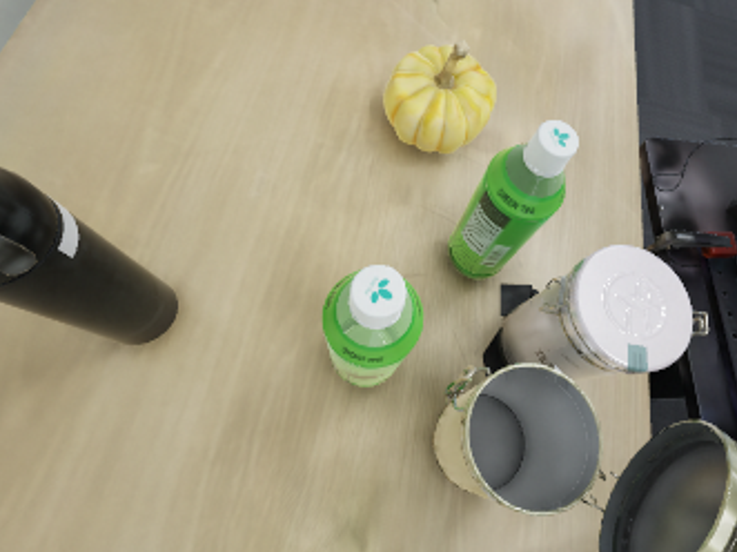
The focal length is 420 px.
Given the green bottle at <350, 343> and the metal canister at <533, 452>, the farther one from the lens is the metal canister.
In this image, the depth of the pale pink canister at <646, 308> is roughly 266 millimetres.
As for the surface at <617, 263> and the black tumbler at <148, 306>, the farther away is the black tumbler at <148, 306>.
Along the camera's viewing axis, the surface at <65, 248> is 272 millimetres out.
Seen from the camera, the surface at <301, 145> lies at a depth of 497 millimetres.
